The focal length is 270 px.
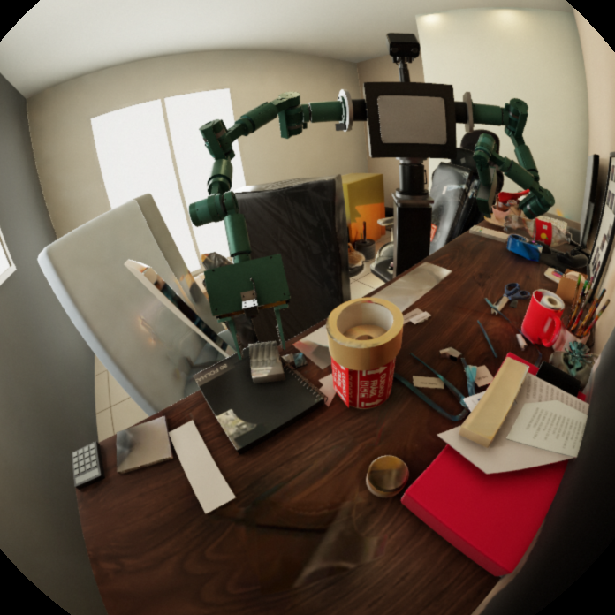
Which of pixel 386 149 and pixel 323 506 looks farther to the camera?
pixel 386 149

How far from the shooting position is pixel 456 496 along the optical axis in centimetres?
23.4

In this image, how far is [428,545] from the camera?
22.2cm

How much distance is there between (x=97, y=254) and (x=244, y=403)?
2.157 ft

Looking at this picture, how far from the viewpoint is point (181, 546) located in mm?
241

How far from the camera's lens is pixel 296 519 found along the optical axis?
28.2cm

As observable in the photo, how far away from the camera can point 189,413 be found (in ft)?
1.453

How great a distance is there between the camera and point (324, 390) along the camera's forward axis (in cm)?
46.4

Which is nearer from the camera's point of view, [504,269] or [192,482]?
[192,482]

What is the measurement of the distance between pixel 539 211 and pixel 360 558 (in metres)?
1.013

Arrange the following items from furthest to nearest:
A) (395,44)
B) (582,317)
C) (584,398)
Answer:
(395,44) > (582,317) > (584,398)

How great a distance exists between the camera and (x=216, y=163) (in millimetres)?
580

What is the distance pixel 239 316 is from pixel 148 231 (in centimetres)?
49.1

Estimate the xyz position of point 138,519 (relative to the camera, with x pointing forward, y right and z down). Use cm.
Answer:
(26.6, -25.1, 32.3)

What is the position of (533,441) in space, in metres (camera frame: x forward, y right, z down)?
(0.238, 0.293, 0.178)

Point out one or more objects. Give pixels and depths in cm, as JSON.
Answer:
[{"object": "grey rectangular block", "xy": [266, 365], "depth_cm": 48.6}, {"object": "long white slab", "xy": [210, 479], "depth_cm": 33.3}, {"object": "silver-beige square slab", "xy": [139, 448], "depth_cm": 36.7}, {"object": "black spiral notebook", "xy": [231, 392], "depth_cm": 45.9}, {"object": "angular panel", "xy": [202, 329], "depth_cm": 50.8}, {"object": "small yellowish cylinder", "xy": [379, 481], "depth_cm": 28.3}]

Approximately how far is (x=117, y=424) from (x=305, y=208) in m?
1.735

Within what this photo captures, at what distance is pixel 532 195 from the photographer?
620 millimetres
